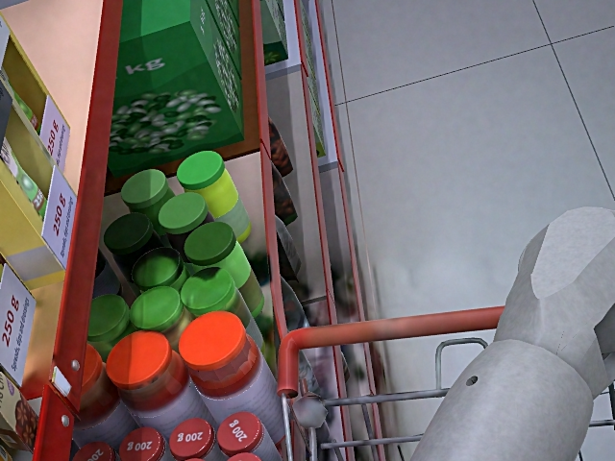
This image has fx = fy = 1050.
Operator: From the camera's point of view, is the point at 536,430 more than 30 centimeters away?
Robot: yes
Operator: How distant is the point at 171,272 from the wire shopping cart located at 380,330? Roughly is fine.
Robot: 29 centimeters
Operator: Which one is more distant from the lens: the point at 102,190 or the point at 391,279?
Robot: the point at 391,279
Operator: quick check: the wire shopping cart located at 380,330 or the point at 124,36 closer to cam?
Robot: the wire shopping cart located at 380,330
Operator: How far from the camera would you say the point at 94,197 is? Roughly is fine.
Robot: 112 centimeters
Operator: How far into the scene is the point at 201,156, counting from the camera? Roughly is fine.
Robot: 149 centimeters
